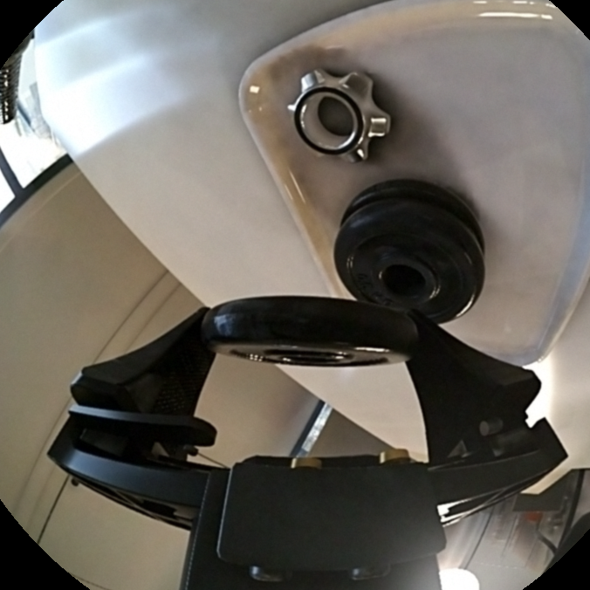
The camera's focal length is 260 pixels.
The silver nut at pixel (376, 124) — how much sideways and how much up or down to line up?
(a) 1.2in left, 3.7in up
(b) 1.2in left, 3.7in down
(c) 1.2in right, 3.7in down
(d) 1.2in right, 3.7in up
d
How far does the hand need to go straight ahead to be even with the silver nut at pixel (376, 124)?
0.9in
